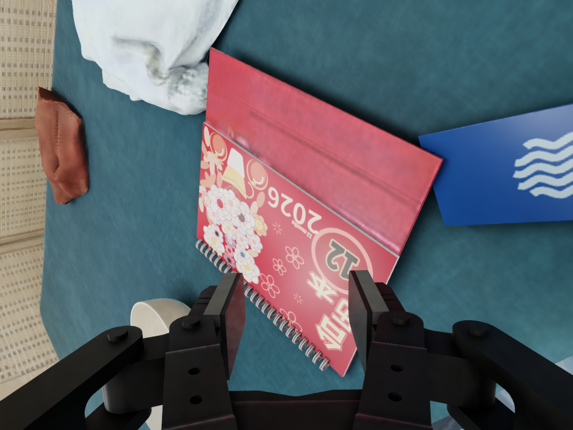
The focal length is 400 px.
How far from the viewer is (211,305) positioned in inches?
4.95

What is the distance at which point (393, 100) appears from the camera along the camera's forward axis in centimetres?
25.9

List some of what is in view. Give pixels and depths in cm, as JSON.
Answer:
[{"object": "reddish-brown cloth", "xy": [72, 180], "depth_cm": 65.0}, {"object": "red spiral-bound calendar", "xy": [268, 154], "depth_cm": 32.4}]

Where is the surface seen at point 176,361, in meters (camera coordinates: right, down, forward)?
(-0.024, 0.031, 0.086)

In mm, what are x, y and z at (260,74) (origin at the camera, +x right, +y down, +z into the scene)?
(-20, -105, 302)

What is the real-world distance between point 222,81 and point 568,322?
0.959ft

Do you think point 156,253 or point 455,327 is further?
point 156,253

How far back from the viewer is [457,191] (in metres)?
0.225

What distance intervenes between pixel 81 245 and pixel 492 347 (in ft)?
2.619

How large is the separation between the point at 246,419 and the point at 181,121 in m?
0.397

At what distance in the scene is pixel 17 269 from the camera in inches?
50.63

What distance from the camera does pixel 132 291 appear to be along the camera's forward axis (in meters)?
0.641

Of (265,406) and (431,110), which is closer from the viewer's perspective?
(265,406)

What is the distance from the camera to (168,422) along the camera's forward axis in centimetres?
6.9

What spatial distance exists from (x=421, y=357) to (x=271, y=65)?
0.937ft

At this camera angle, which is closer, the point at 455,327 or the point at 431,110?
the point at 455,327

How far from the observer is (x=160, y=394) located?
0.354 ft

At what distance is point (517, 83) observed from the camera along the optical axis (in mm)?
210
